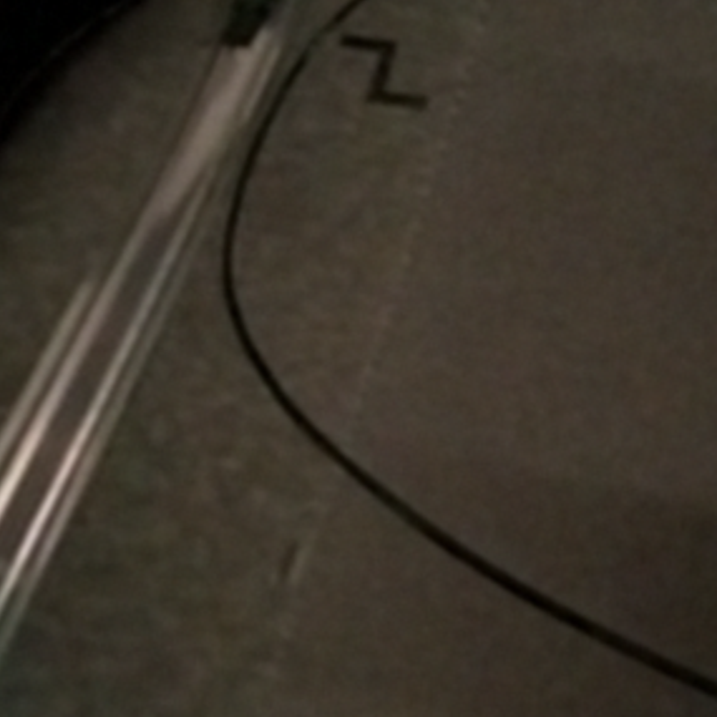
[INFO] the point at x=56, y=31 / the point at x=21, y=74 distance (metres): 0.07
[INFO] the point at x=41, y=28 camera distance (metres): 1.52
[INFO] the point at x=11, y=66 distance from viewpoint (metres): 1.50
